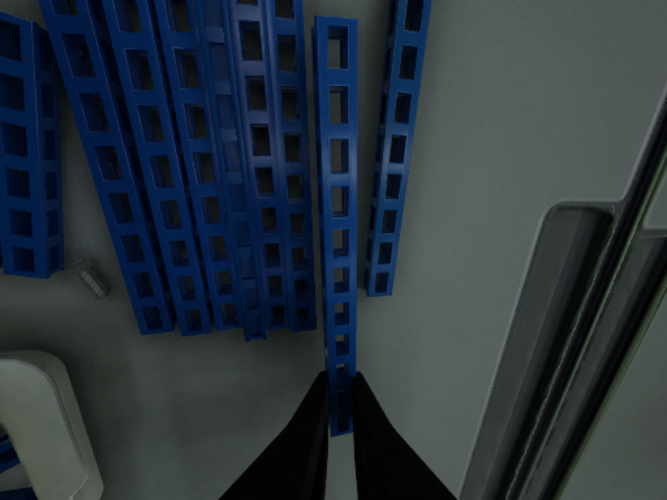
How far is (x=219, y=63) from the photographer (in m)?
0.07

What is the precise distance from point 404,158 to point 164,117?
6.9 cm

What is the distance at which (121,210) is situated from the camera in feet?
0.26

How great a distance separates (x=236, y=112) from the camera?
0.234 feet

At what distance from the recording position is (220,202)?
0.08 metres

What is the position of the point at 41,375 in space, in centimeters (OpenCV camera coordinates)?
(-7.2, 3.1, 6.6)

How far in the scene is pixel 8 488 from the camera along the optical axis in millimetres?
104

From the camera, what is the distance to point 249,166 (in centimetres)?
7.8

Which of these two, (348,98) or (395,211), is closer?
(348,98)

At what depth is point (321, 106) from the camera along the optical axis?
6.4cm

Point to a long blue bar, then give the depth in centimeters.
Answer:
[348,35], 6.1 centimeters

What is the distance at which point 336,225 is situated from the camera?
74 mm

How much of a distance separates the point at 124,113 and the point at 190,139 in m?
0.02

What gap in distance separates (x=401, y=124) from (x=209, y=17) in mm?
57

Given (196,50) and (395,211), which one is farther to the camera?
(395,211)

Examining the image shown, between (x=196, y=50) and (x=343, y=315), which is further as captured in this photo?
(x=343, y=315)

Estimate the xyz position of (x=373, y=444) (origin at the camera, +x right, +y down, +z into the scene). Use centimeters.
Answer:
(0.9, 4.2, 5.9)

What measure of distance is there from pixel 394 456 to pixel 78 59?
117 millimetres
